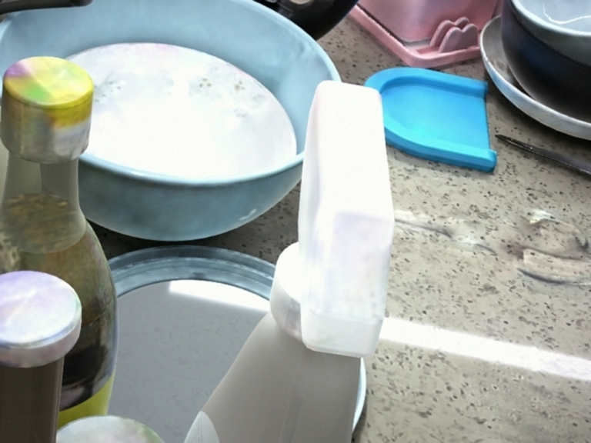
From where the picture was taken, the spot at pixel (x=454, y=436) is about 63.1 cm away.
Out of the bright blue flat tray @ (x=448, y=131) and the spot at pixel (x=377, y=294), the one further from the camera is the bright blue flat tray @ (x=448, y=131).
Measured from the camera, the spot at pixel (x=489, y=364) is 68.0 cm away.
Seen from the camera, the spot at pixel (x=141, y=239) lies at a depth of 70.4 cm.
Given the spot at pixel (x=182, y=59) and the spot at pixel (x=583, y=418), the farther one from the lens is the spot at pixel (x=182, y=59).
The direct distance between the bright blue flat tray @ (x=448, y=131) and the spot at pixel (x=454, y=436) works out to 29.7 cm.
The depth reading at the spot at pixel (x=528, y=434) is 64.3 cm.
